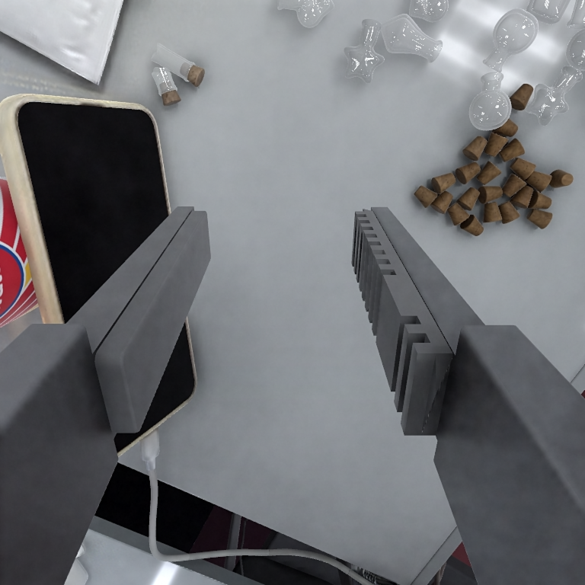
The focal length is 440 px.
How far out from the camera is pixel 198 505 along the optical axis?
1215 mm

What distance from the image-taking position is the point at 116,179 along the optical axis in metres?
0.203

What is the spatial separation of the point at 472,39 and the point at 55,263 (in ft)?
0.699

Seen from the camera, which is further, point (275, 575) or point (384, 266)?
point (275, 575)

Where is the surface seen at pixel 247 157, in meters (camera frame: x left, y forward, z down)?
(0.023, 0.229, -0.070)

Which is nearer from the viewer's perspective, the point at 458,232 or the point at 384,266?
the point at 384,266

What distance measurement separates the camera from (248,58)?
215mm

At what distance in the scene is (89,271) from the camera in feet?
0.636

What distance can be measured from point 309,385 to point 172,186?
0.457ft

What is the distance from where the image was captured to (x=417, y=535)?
297 millimetres

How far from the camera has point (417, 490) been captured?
0.286m

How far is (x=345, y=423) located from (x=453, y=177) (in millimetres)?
157

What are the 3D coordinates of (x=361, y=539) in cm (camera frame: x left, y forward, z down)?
(-4.7, 30.0, 16.8)

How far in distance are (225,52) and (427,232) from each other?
0.449 ft

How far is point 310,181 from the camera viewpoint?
9.10 inches

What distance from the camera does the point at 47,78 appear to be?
0.728ft

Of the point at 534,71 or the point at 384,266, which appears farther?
the point at 534,71
